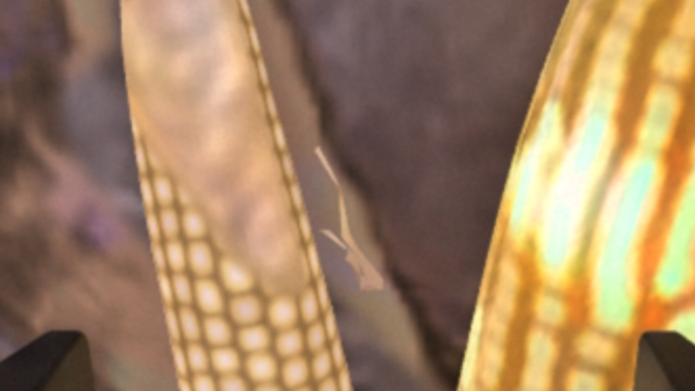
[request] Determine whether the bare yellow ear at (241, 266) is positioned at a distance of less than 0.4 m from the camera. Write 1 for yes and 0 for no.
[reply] 1
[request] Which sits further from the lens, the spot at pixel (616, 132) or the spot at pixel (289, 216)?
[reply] The farther one is the spot at pixel (289, 216).
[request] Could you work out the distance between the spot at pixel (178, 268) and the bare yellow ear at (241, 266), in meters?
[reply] About 0.012 m apart.
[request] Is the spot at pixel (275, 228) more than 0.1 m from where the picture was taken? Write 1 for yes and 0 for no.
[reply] 1
